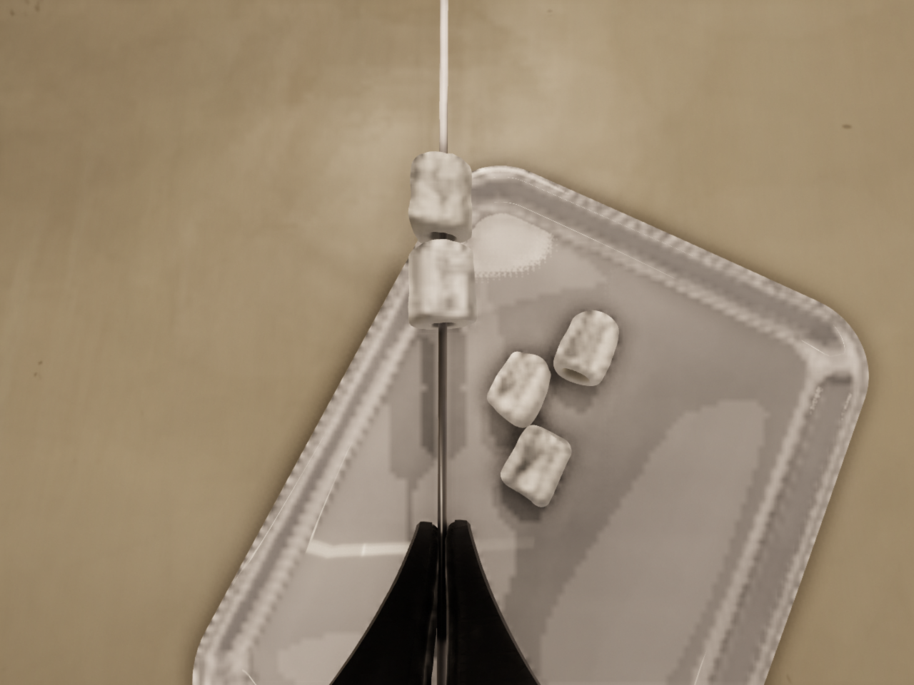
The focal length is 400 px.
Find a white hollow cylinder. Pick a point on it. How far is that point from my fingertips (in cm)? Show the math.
Where the fingertips would meet: at (443, 548), depth ≈ 11.8 cm
White hollow cylinder: at (443, 264), depth ≈ 11.0 cm
Forward = object depth - fingertip depth = 11.0 - 11.8 = -0.8 cm
Right of the fingertips ≈ 0.0 cm
Down from the fingertips ≈ -8.2 cm
Total distance = √(forward² + right² + down²) = √((-0.8)² + 0.0² + (-8.2)²) = 8.2 cm
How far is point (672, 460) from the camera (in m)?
0.166
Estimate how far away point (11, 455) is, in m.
0.177
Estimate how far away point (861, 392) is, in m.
0.161
